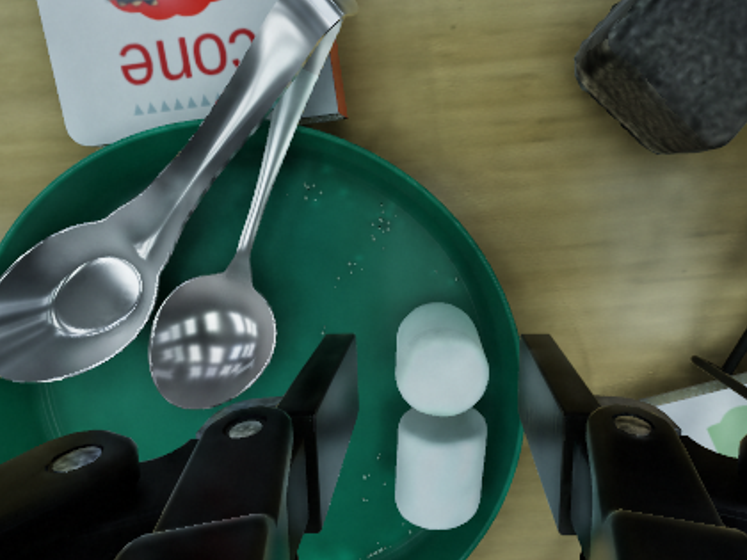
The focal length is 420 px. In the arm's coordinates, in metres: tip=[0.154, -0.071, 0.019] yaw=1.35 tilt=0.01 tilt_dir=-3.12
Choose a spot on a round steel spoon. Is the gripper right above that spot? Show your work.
Round steel spoon: pixel (201, 326)
Going straight down, the gripper lands at: (439, 340)
Gap right in the picture ≈ -0.085 m
Gap up in the picture ≈ -0.006 m (as if seen from straight overhead; perspective puts the point's pixel above the landing spot)
Picture right, in the arm's axes = (cos(yaw), sin(yaw)) = (cos(1.35), sin(1.35)) = (0.219, 0.976)
Picture up, in the arm's axes = (-sin(yaw), cos(yaw)) = (-0.976, 0.219)
Move = gap right · picture right + gap up · picture up = -0.085 · (0.219, 0.976) + (-0.006) · (-0.976, 0.219) = (-0.013, -0.084) m
Goal = tip + move = (0.154, -0.071) + (-0.013, -0.084) = (0.141, -0.155) m
Distance to move = √((-0.013)² + (-0.084)²) = 0.085 m
Lined up (within 0.02 m)? 0.085 ≥ 0.02, so no
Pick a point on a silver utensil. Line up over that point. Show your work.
Silver utensil: pixel (41, 306)
Going straight down, the gripper lands at: (439, 340)
Gap right in the picture ≈ -0.136 m
Gap up in the picture ≈ 0.003 m
Picture right, in the arm's axes = (cos(yaw), sin(yaw)) = (cos(1.35), sin(1.35)) = (0.219, 0.976)
Picture up, in the arm's axes = (-sin(yaw), cos(yaw)) = (-0.976, 0.219)
Move = gap right · picture right + gap up · picture up = -0.136 · (0.219, 0.976) + 0.003 · (-0.976, 0.219) = (-0.033, -0.132) m
Goal = tip + move = (0.154, -0.071) + (-0.033, -0.132) = (0.121, -0.203) m
Distance to move = √((-0.033)² + (-0.132)²) = 0.136 m
Lined up already (within 0.02 m)? 0.136 ≥ 0.02, so no
